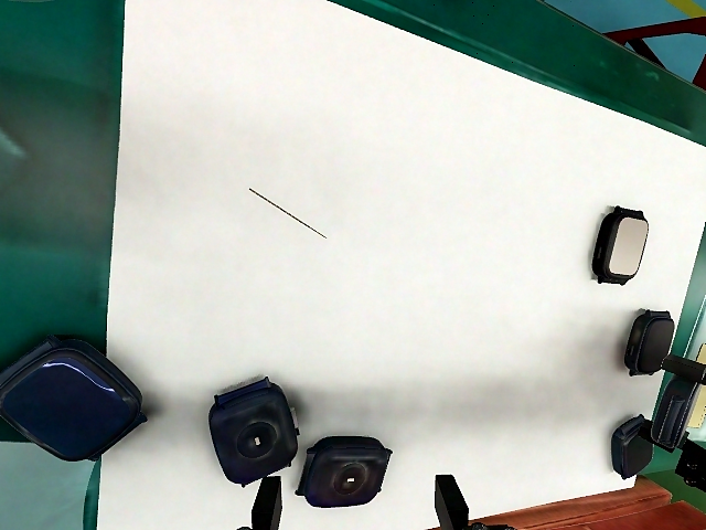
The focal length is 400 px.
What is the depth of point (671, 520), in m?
0.358
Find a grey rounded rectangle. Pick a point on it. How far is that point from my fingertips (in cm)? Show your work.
Where the fingertips would meet: pixel (358, 495), depth ≈ 16.3 cm
Grey rounded rectangle: pixel (629, 233), depth ≈ 29.3 cm
Forward = object depth − fingertip depth = 29.3 − 16.3 = 13.0 cm
Right of the fingertips ≈ 19.8 cm
Down from the fingertips ≈ -11.6 cm
Straight-line distance = √(forward² + right² + down²) = √(13.0² + 19.8² + (-11.6)²) = 26.4 cm
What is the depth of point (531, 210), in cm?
27.3
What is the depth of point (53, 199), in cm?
17.1
